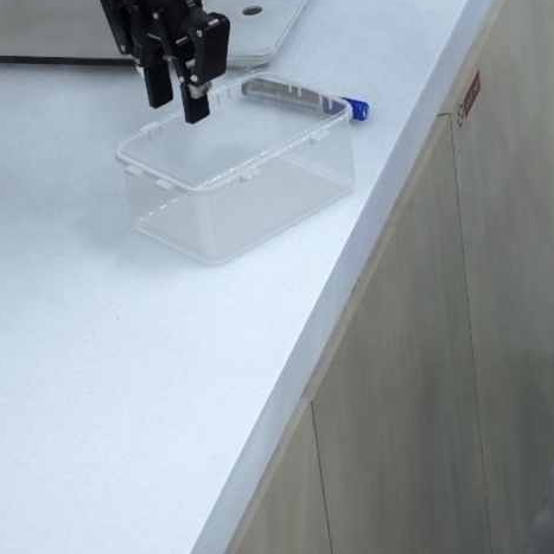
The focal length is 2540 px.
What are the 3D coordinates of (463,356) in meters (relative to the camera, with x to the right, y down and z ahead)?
(0.182, 0.078, 2.482)

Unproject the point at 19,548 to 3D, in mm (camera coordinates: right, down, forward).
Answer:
(-176, 185, 1736)

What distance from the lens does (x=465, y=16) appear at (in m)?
2.373

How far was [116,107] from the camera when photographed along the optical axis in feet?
7.465

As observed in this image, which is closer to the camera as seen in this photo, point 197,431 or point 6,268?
point 197,431

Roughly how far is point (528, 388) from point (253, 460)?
39.26 inches

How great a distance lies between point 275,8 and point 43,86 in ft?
0.746

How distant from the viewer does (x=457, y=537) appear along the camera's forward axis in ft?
8.198

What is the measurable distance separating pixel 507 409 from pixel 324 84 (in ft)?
1.838

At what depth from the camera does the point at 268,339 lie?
6.303 ft

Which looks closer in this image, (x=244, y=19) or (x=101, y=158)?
(x=101, y=158)

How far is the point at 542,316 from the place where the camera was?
9.302 feet

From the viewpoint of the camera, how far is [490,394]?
2.606 meters

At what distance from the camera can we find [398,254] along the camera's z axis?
2228mm

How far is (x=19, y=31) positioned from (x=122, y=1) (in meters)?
0.281

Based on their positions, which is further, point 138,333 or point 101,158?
point 101,158

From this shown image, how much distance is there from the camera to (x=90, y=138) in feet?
7.320
